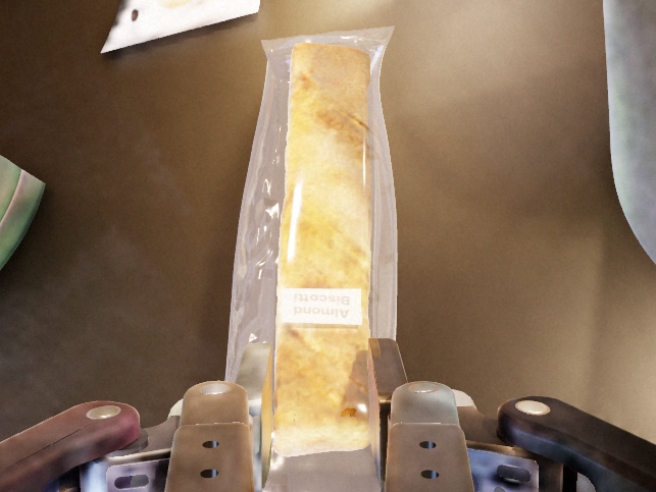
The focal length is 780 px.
Measured from the camera, the surface at [583, 124] is 37.5 centimeters away.
The camera is separated from the surface at [384, 111] by 39.5 centimeters.
The distance from the camera to the surface at [484, 197] is 37.0 centimeters.
Measured point to point, the surface at [583, 124] and the surface at [66, 77] are 27.6 centimeters apart.
